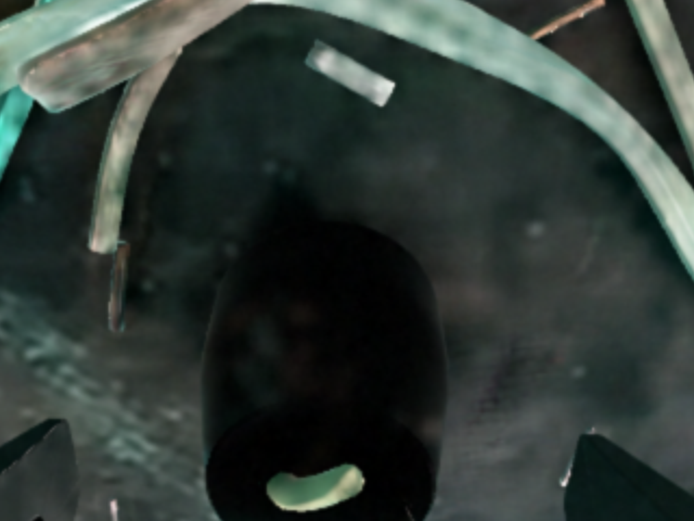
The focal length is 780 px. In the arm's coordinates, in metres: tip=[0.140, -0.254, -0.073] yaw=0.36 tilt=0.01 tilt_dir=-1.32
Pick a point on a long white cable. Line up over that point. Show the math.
Long white cable: pixel (55, 77)
Going straight down, the gripper lands at: (321, 411)
Offset right in the picture ≈ -0.034 m
Offset up in the picture ≈ 0.054 m
Picture right, in the arm's axes = (cos(yaw), sin(yaw)) = (cos(0.36), sin(0.36)) = (0.936, 0.352)
Picture up, in the arm's axes = (-sin(yaw), cos(yaw)) = (-0.352, 0.936)
Move = offset right * picture right + offset up * picture up = -0.034 * (0.936, 0.352) + 0.054 * (-0.352, 0.936) = (-0.051, 0.039) m
Goal = tip + move = (0.140, -0.254) + (-0.051, 0.039) = (0.089, -0.215) m
Length of the move = sqrt((-0.051)^2 + 0.039^2) = 0.064 m
Lined up before the move (within 0.02 m)? 0.064 >= 0.02, so no
